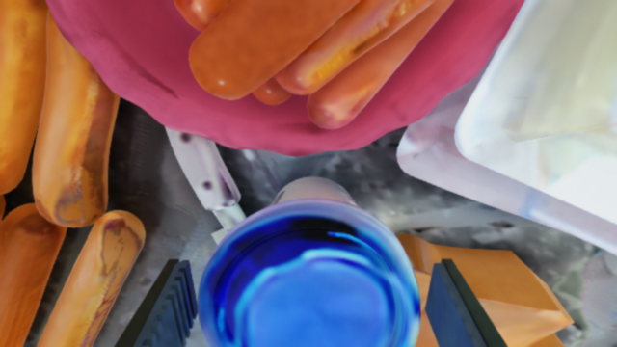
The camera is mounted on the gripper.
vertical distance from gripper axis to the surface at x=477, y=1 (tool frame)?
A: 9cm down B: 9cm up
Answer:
B
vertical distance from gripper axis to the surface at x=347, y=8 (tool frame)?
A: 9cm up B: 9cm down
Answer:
A
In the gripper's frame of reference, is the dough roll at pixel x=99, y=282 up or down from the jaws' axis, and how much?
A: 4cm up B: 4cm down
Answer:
B
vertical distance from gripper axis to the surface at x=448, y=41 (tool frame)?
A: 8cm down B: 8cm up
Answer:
B
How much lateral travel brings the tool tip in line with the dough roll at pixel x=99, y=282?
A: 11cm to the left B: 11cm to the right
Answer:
A
